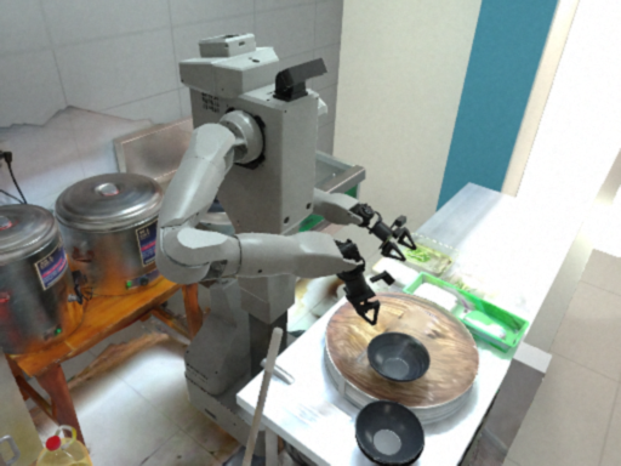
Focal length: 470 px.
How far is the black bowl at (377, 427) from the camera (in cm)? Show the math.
Actual size ≈ 17.5 cm
Opposite edges: (364, 406), (414, 457)
Size in pixels = √((414 - 364)² + (457 - 406)²) = 71 px
Depth = focal length · actual size / size in pixels = 470 · 17.5 / 71 = 115.8 cm
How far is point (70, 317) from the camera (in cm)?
181.1
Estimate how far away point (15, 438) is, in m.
1.772
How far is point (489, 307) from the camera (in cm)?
168.6
